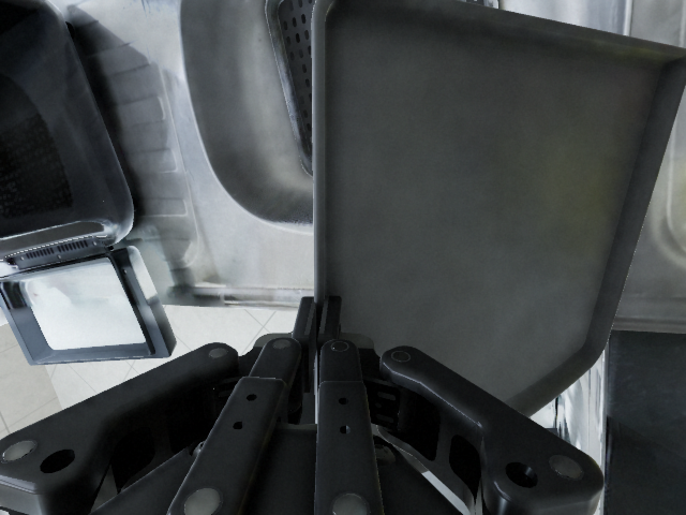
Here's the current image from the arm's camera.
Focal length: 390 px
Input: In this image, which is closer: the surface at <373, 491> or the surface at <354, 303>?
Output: I'd say the surface at <373, 491>.
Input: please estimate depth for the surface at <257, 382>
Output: 97 millimetres, roughly.
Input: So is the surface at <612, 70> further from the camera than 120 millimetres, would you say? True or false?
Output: true
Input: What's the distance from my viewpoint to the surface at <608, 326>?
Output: It's roughly 305 millimetres from the lens.
